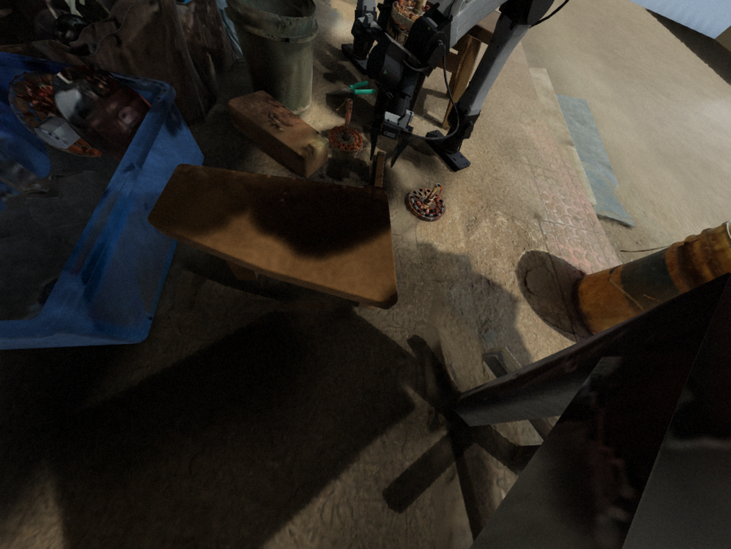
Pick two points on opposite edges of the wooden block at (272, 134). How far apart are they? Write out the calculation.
Actual span ≈ 13.7 cm
Edge pixels: (263, 148), (291, 111)
Span in pixels = sqrt((291 - 263)^2 + (148 - 111)^2) = 46 px
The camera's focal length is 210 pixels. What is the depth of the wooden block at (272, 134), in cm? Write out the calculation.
Distance from the camera = focal length * actual span / span in pixels = 210 * 13.7 / 46 = 62.5 cm
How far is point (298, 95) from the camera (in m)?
0.69
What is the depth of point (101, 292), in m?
0.32
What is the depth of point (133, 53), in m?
0.45
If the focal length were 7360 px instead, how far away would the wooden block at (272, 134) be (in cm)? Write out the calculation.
Distance from the camera = focal length * actual span / span in pixels = 7360 * 13.7 / 46 = 2192.0 cm
